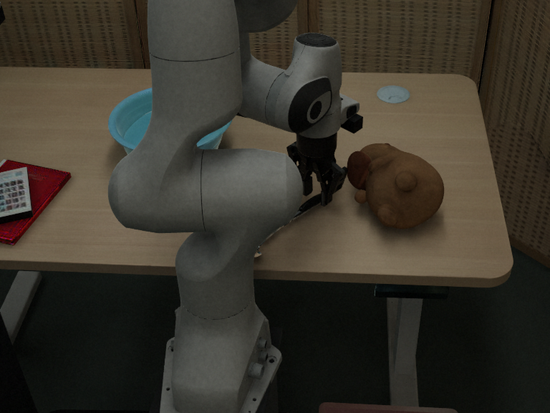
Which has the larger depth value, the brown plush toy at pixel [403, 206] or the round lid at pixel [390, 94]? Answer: round lid
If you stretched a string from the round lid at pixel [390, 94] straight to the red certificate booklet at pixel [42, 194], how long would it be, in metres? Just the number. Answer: 0.82
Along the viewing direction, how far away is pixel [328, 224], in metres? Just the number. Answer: 1.49
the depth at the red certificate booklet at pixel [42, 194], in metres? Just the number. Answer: 1.57
